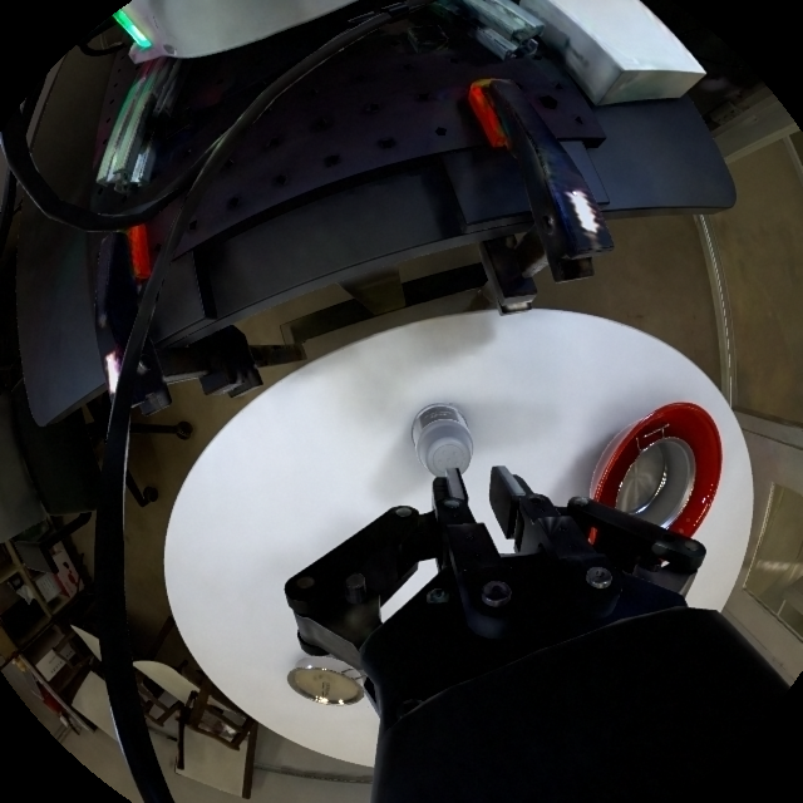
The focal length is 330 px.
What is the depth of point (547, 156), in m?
0.089
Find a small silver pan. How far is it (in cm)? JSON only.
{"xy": [325, 661], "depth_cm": 30.8}
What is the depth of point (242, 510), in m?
0.288
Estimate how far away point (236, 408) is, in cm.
103.0
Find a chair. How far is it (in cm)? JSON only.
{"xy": [166, 675], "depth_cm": 87.1}
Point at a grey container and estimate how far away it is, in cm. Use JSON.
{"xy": [437, 424], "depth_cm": 21.4}
